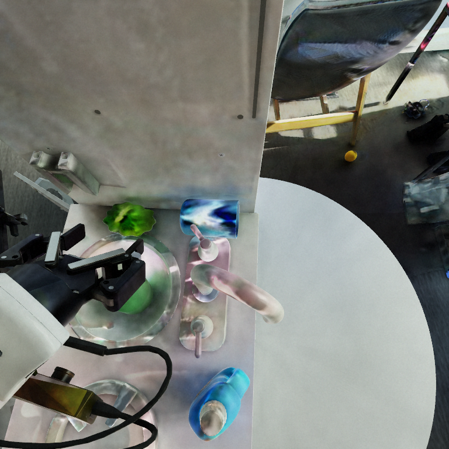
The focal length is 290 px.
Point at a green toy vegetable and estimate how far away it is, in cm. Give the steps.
Location: (127, 217)
Opposite edges: (107, 211), (151, 228)
Span in the image = sqrt((151 - 107)^2 + (228 - 211)^2) = 47 px
Real span ≈ 7.0 cm
Depth = focal length * real span / span in the image = 290 * 7.0 / 47 = 43.2 cm
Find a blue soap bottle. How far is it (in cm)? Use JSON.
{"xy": [225, 390], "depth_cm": 27.6}
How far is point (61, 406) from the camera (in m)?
0.253
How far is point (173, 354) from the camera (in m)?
0.378
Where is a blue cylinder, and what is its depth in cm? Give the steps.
Location: (222, 226)
Opposite edges: (208, 236), (209, 199)
Span in the image = sqrt((209 - 208)^2 + (236 - 199)^2) = 37 px
Real span ≈ 5.1 cm
Depth = focal length * real span / span in the image = 290 * 5.1 / 37 = 40.0 cm
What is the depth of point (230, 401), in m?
0.271
